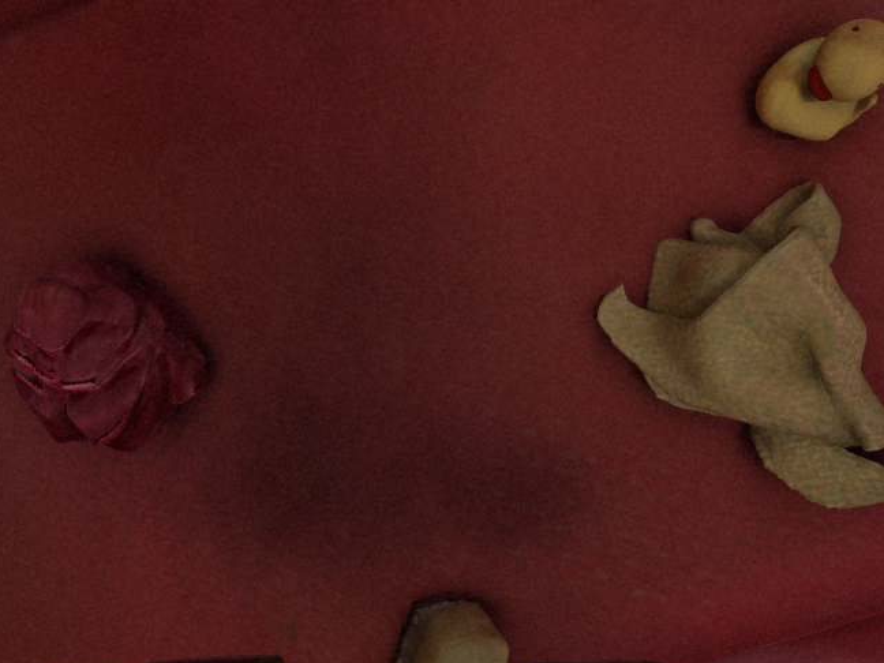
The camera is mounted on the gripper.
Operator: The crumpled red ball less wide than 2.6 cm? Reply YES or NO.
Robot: NO.
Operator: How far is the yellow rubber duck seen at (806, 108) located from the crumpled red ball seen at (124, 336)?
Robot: Roughly 20.0 cm in a straight line.
